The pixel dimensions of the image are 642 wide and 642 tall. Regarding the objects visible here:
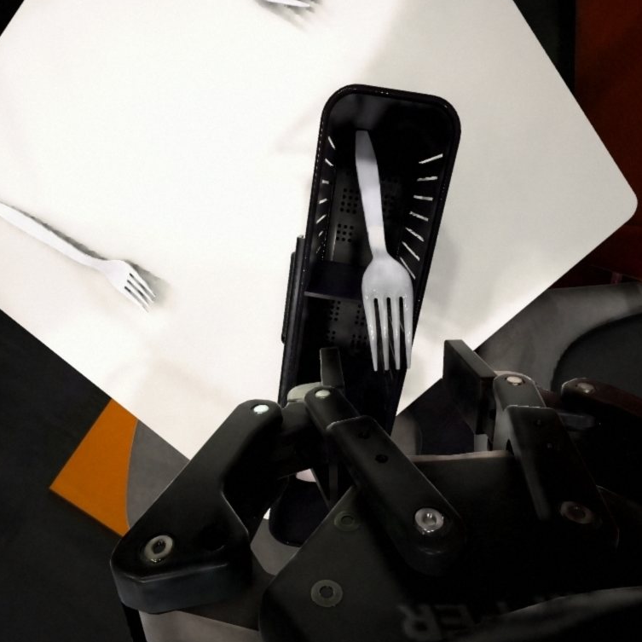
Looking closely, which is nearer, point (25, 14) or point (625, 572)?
point (625, 572)

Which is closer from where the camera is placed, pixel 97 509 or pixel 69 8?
pixel 69 8

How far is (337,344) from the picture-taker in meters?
0.312

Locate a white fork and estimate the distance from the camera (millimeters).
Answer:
(383,278), 200 millimeters

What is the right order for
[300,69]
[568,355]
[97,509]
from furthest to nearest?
[97,509], [568,355], [300,69]

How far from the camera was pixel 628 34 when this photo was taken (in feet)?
1.717

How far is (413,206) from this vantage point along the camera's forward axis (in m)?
0.248

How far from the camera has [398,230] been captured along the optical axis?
0.280m

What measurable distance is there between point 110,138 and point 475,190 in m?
0.270

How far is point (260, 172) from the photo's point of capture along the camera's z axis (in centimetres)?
29.4

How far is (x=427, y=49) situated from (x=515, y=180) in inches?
4.09

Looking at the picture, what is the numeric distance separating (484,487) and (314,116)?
0.266m

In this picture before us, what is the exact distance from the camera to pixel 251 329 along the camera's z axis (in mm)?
334

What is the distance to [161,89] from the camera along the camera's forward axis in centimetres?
28.4

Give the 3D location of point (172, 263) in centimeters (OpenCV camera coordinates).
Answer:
(-12.0, -4.6, 32.3)

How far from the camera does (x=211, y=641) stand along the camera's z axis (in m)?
0.070

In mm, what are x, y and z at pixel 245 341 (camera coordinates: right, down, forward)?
(-64, 17, 338)

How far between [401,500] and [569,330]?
57.5 centimetres
